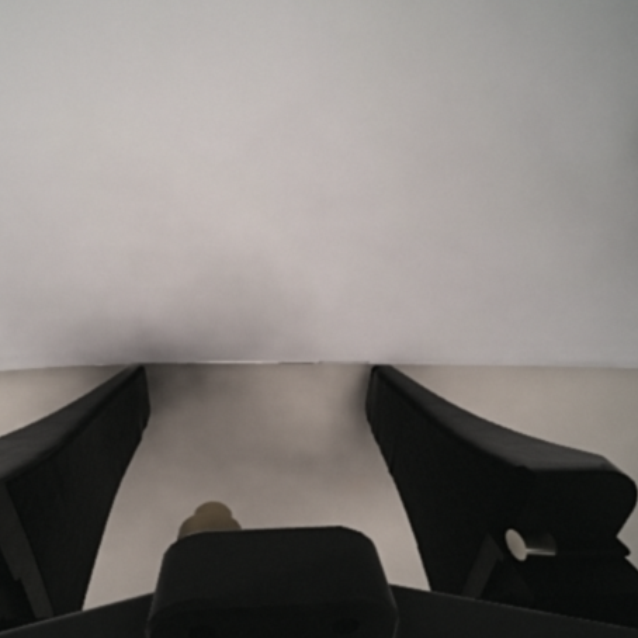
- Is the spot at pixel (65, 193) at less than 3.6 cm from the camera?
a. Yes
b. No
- b
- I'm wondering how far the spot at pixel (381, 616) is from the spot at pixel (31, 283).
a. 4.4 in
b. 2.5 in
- a
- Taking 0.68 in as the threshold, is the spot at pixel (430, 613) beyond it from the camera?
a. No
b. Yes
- b
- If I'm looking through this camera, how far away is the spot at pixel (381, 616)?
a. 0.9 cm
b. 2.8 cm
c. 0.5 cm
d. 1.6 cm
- b
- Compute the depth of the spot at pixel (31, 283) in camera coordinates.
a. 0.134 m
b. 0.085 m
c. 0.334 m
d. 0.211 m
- b
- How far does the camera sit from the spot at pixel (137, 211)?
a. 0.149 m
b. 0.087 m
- b
